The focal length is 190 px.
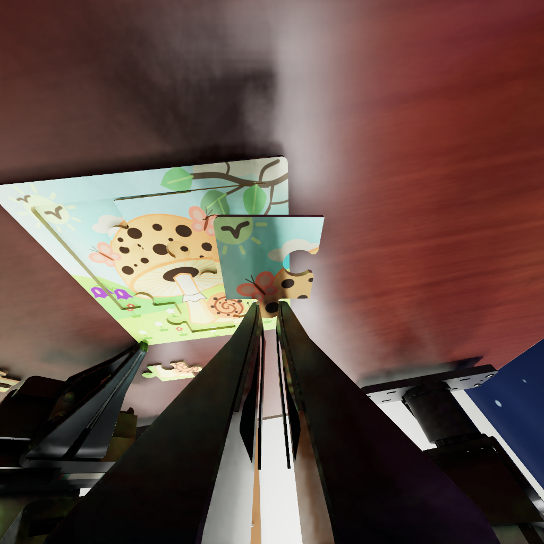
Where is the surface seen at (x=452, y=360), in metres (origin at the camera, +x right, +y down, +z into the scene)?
(0.285, 0.140, 0.294)

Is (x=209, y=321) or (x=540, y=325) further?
(x=540, y=325)

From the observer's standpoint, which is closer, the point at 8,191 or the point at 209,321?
the point at 8,191

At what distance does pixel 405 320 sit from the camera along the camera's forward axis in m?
0.207

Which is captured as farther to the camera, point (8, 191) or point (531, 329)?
point (531, 329)

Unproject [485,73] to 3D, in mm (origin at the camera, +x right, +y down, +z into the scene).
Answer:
(96, -89, 84)

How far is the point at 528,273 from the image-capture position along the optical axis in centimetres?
17.7

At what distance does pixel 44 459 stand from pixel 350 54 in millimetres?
298

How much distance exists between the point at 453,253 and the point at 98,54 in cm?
23.6

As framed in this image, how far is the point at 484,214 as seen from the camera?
13.1 cm

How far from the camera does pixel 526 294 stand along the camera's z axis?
19.8 centimetres

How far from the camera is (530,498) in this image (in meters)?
0.182

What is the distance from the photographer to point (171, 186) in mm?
95

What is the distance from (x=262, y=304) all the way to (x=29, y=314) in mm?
195

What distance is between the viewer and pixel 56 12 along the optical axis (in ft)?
0.209

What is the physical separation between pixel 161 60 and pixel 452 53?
0.120 m

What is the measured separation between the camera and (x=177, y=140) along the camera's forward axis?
8.8 centimetres

